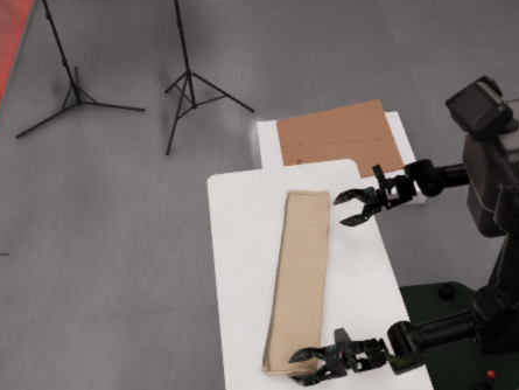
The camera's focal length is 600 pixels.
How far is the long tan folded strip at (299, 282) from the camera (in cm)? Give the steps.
Physical size ≈ 16.9 cm
Endpoints: (275, 280), (325, 286)
Apparent size = √((325 - 275)² + (286 - 280)²) = 50 px
Depth = focal length · physical size / apparent size = 600 · 16.9 / 50 = 202.8 cm
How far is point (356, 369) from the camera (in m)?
1.700
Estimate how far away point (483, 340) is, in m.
1.589
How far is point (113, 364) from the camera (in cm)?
279.5
